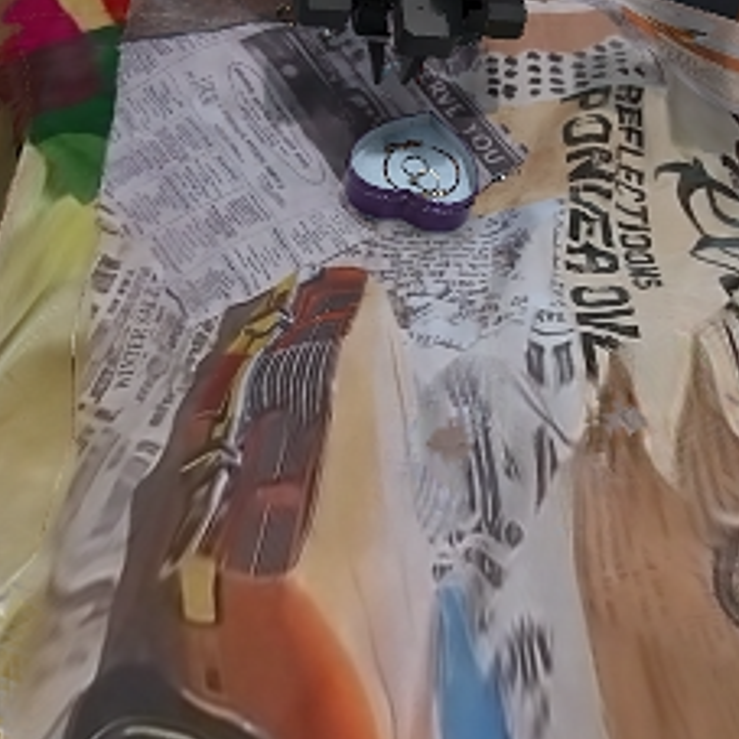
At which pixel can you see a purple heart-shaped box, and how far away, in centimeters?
(418, 213), 123.1 centimeters

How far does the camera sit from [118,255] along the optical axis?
120.4 cm

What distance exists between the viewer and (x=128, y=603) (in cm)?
104.6

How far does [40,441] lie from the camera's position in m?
1.118

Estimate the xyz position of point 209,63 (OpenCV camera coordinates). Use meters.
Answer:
(-0.134, -0.258, 1.310)

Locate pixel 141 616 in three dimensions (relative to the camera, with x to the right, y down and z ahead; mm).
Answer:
(-151, 164, 1043)

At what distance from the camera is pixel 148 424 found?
1.110m

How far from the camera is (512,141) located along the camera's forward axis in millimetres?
1305

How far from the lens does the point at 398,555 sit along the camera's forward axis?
3.577 ft

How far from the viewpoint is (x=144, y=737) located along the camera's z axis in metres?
0.989

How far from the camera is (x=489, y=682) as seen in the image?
1.041m
